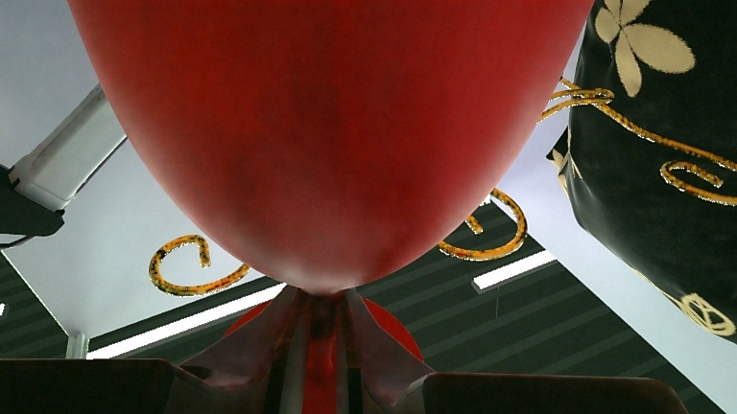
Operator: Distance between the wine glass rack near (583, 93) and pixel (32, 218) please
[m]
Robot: 0.561 m
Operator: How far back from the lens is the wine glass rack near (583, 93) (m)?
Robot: 0.324 m
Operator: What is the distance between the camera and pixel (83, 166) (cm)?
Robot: 55.9 cm
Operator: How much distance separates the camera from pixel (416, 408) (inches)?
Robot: 1.4 in
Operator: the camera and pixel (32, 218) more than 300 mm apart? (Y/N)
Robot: Y
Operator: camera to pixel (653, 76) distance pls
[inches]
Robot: 13.9 in
